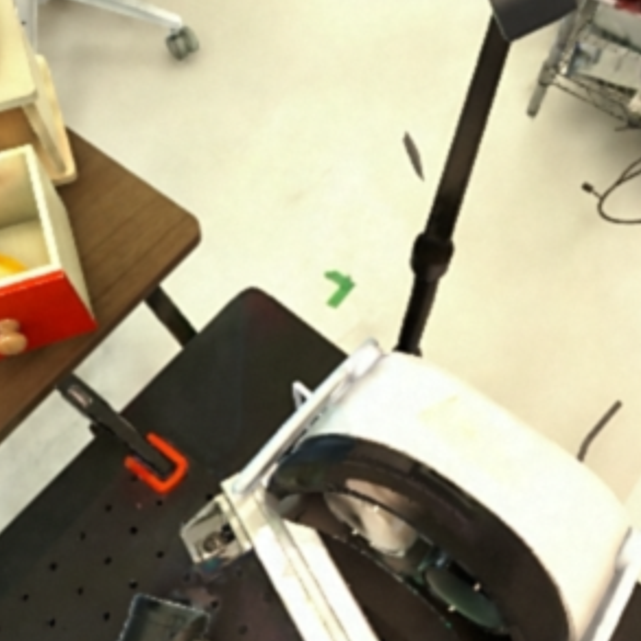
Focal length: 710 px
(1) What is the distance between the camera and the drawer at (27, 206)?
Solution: 0.59 m
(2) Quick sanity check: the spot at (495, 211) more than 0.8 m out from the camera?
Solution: Yes
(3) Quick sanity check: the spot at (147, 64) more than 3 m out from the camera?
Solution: No
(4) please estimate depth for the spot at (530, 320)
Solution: 1.38 m
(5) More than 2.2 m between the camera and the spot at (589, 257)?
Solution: No
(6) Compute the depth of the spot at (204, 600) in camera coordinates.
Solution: 0.47 m
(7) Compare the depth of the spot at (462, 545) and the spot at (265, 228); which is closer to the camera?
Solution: The spot at (462, 545)
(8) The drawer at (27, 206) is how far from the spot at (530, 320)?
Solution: 1.03 m
